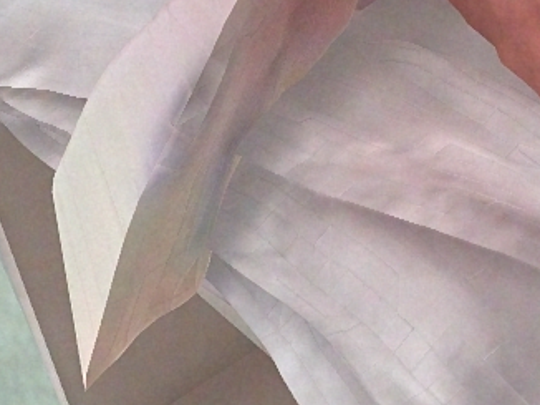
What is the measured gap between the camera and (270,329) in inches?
7.74

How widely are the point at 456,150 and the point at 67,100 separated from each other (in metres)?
0.114

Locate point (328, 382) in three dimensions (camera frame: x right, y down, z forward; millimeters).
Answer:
(12, 35, 183)

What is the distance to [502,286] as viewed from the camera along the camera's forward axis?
0.188 metres

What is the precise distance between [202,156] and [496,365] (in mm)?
74

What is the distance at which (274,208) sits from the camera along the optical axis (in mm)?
210

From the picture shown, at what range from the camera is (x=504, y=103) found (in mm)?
215

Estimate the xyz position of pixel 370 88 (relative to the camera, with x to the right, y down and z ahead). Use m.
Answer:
(0.024, -0.027, 0.227)

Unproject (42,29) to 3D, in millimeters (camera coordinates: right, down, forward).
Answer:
(-65, -50, 282)

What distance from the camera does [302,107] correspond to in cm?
22.9

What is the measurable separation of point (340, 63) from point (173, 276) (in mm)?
74

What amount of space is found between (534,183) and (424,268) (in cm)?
3.3

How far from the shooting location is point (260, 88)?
218 mm

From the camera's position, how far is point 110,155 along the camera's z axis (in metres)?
0.207

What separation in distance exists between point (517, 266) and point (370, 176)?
1.41 inches

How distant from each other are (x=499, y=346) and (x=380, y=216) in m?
0.039

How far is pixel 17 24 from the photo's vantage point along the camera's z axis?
0.292 meters

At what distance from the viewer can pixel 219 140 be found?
0.203 m
